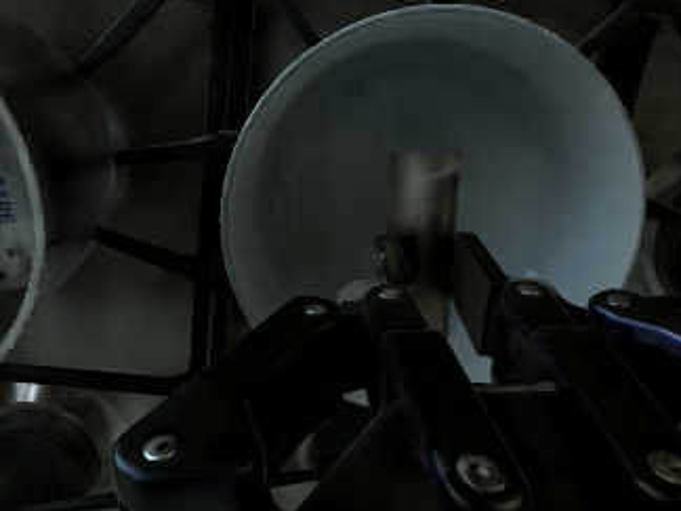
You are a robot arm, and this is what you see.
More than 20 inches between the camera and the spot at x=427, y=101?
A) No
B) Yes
A)

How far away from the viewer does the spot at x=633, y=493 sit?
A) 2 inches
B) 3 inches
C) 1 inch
B)

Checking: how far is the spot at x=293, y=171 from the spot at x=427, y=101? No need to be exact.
3 inches.

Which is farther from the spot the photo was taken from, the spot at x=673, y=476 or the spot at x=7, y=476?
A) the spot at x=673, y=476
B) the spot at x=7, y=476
B)

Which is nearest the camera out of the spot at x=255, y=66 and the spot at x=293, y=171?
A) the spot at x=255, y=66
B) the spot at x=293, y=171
B)

